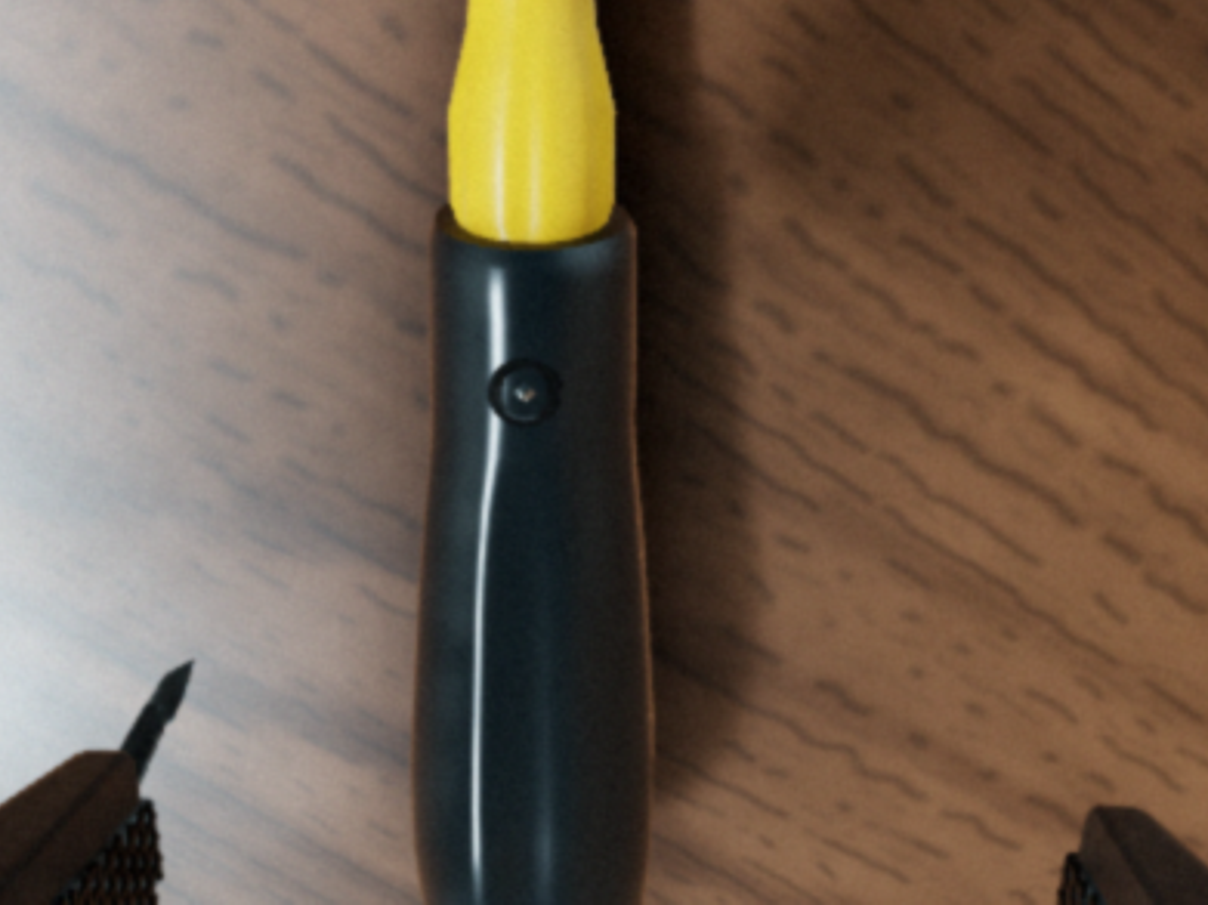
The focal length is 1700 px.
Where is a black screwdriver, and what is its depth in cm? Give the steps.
Pixel: (573, 656)
Endpoints: (430, 349), (635, 349)
Size in pixels = 635 − 430 = 205 px
Physical size ≈ 1.7 cm
Distance = focal length × physical size ÷ size in pixels = 1700 × 1.7 ÷ 205 = 14.1 cm
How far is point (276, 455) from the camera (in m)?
0.159
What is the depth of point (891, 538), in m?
0.159
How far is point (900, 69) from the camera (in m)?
0.139
